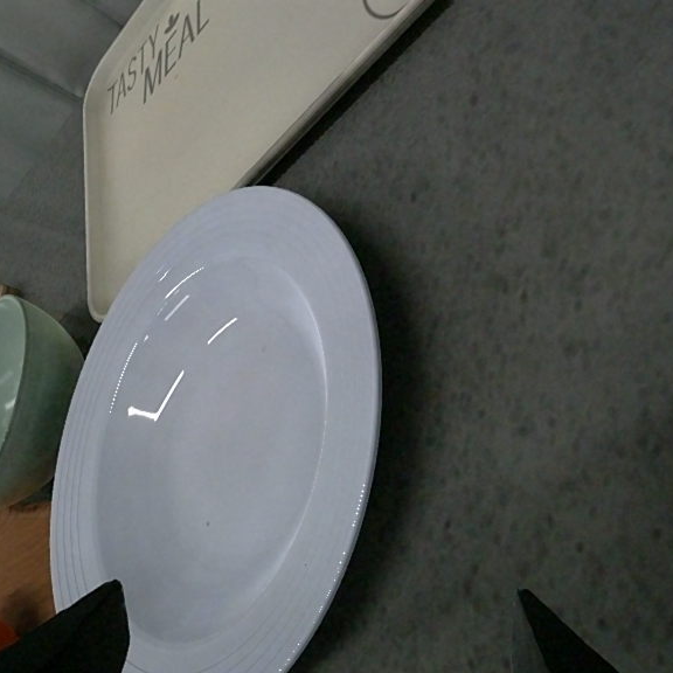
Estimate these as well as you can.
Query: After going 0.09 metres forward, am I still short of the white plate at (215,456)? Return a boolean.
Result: true
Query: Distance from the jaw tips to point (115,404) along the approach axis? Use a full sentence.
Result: The forward offset of point (115,404) from the gripper's fingertips along the gripper's pointing direction is 0.238 metres.
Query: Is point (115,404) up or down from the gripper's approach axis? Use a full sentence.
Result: In the gripper's own frame, the vertical direction toward point (115,404) is down.
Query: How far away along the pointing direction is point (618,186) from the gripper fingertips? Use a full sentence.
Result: The fingertips would draw even with point (618,186) after a forward move of 0.142 metres.
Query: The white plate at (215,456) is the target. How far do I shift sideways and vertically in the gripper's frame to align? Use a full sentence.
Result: To line the gripper up with the white plate at (215,456) in its own frame, it should move 0.074 metres left and 0.079 metres down.
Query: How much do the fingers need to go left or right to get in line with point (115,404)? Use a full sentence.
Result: Centering the tool tip on point (115,404) calls for a sideways translation of 0.135 metres left.
